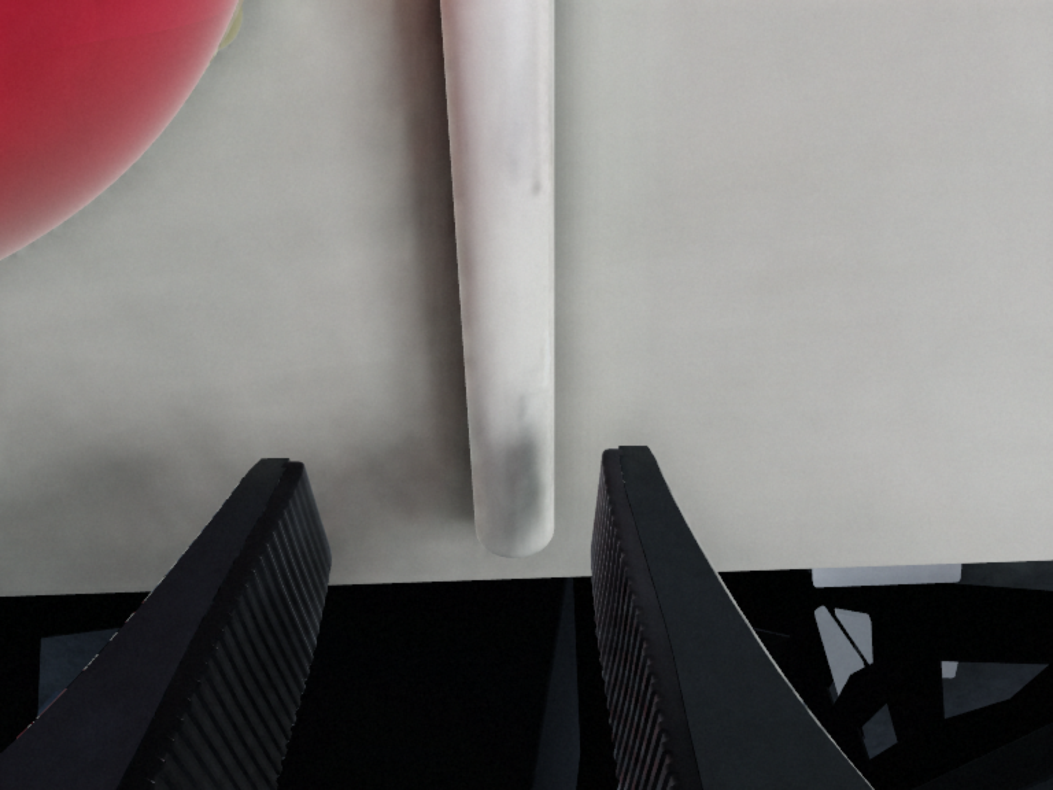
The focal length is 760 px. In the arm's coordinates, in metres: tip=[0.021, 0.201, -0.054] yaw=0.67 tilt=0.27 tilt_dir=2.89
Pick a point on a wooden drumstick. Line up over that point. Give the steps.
Wooden drumstick: at (517, 360)
Spot straight below the gripper: (482, 452)
Error right in the image ≈ 0.006 m
Error up in the image ≈ 0.018 m
Image right, in the arm's axes = (cos(yaw), sin(yaw)) = (cos(0.67), sin(0.67)) = (0.784, 0.621)
Image up, in the arm's axes = (-sin(yaw), cos(yaw)) = (-0.621, 0.784)
Move = error right × image right + error up × image up = 0.006 × (0.784, 0.621) + 0.018 × (-0.621, 0.784) = (-0.006, 0.018) m
New position = tip + move = (0.021, 0.201) + (-0.006, 0.018) = (0.015, 0.219) m
Distance to move = √((-0.006)² + 0.018²) = 0.019 m
Lined up before moving (within 0.02 m)? 0.019 < 0.02, so yes
